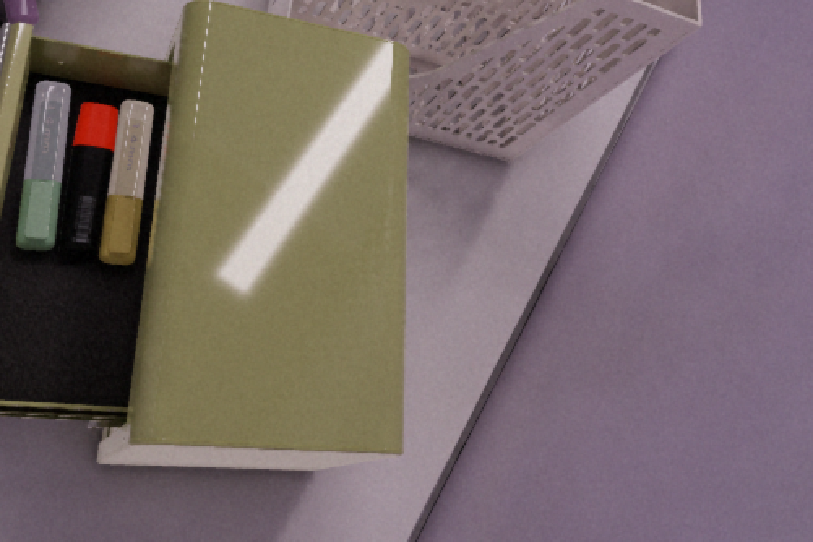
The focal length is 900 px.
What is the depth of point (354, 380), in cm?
53.9
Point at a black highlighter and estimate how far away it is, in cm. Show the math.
Position in the image: (83, 197)
Edges: (77, 254), (93, 146)
Size in pixels = √((93 − 77)² + (254 − 146)²) = 109 px
Physical size ≈ 7.5 cm
Distance = focal length × physical size ÷ size in pixels = 900 × 7.5 ÷ 109 = 61.9 cm
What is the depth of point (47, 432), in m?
0.636
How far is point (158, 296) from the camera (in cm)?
51.4
